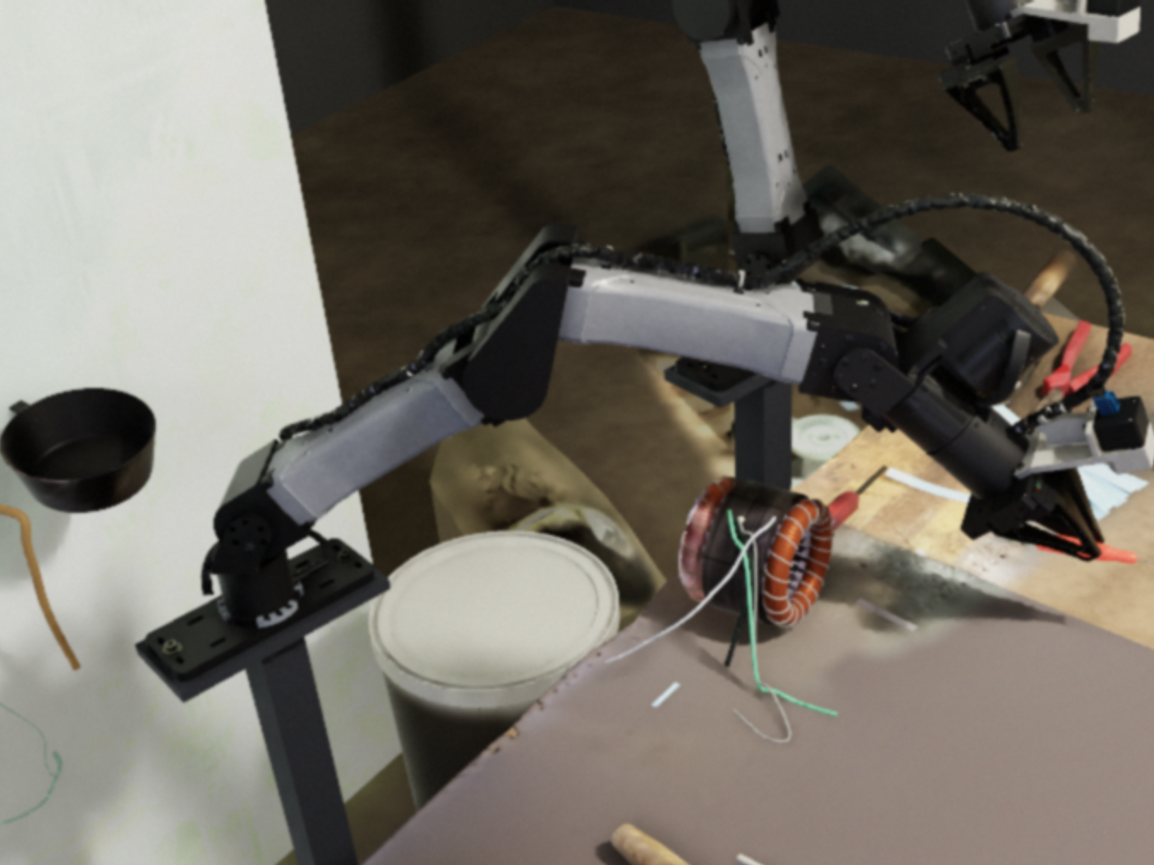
I'm wondering whether the black round pot at [62, 469] is less wide than 1.1 ft. Answer yes or no. -> Yes.
How far off is the orange cord at [36, 576] from whoever took this picture? Tell me briefly. -> Looks like 4.7 ft.
